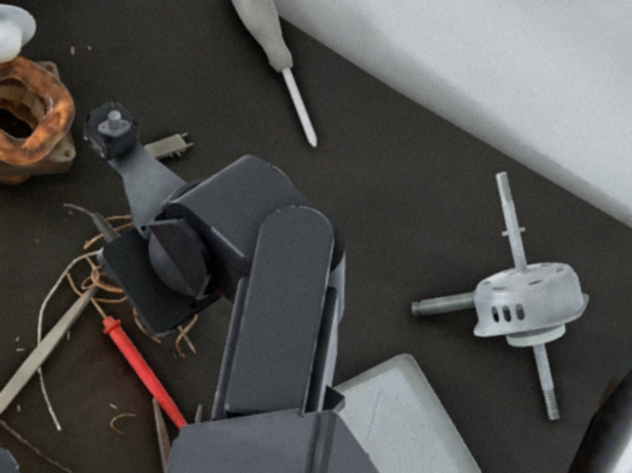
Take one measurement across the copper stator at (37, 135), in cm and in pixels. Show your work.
Actual span: about 7.7 cm
Edges: (37, 62), (37, 175)
Apparent span = 175 - 62 = 113 px
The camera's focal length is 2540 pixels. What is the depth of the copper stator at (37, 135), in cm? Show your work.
Depth = focal length * actual span / apparent span = 2540 * 7.7 / 113 = 173.1 cm
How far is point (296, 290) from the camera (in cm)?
142.8
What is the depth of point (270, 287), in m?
1.429
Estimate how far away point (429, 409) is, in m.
1.732
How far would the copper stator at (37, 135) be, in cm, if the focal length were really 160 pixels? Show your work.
Depth = focal length * actual span / apparent span = 160 * 7.7 / 113 = 10.9 cm
